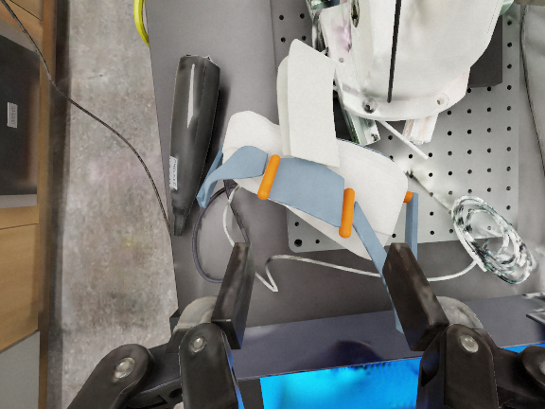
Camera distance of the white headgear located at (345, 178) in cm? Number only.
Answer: 18.9
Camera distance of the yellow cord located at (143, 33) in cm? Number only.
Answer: 37.1
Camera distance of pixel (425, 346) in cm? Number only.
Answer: 7.8
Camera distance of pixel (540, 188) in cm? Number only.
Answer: 27.3
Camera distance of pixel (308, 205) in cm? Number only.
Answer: 16.9
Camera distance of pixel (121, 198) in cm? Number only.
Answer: 112.5
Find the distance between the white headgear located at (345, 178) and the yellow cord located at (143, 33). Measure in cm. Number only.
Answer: 39.1
